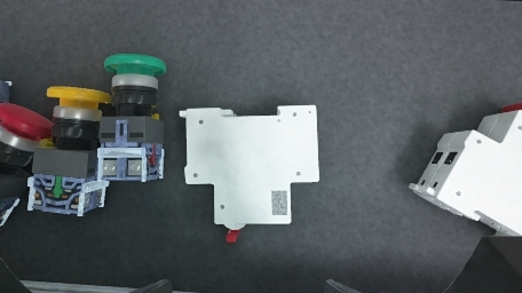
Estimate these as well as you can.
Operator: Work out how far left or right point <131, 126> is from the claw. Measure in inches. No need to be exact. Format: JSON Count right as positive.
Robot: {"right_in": -3}
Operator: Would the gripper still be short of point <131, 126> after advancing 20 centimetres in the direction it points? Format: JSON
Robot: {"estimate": false}
